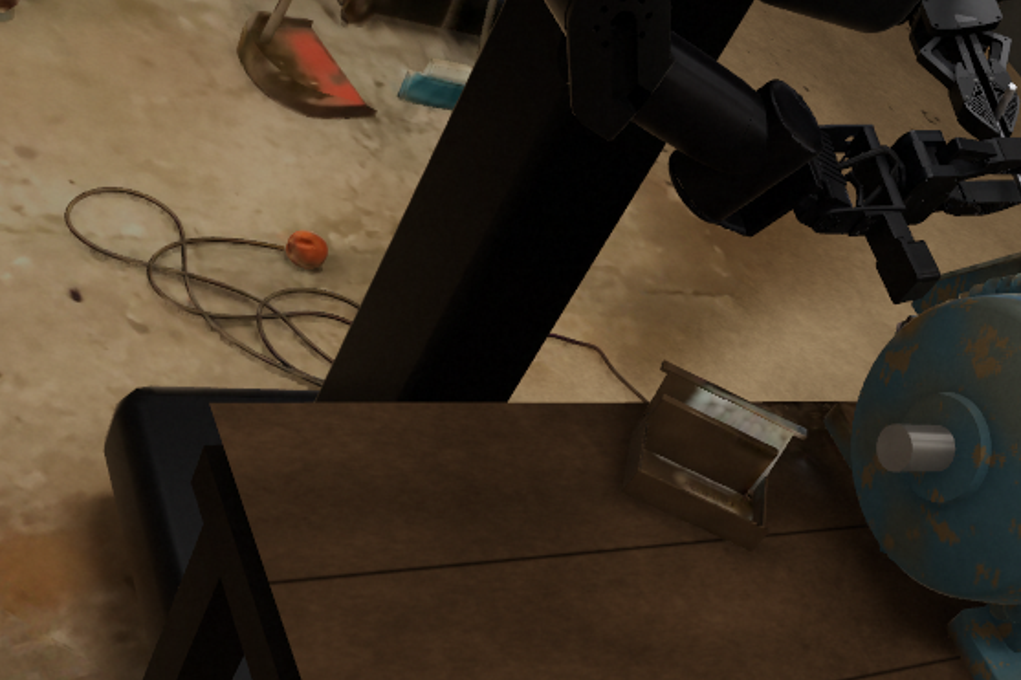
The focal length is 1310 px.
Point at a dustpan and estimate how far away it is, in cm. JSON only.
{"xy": [296, 74], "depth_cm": 276.1}
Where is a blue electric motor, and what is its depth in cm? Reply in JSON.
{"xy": [1014, 446], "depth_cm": 102.0}
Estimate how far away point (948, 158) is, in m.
1.22
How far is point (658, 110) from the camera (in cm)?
102.6
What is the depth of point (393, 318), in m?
1.55
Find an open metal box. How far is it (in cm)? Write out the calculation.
Location: (691, 451)
Endpoints: (681, 520), (738, 396)
Apparent size = sqrt((738 - 681)^2 + (520 - 396)^2) = 136 px
Actual size ≈ 12.4 cm
Distance = focal length * actual size / apparent size = 1310 * 12.4 / 136 = 119.4 cm
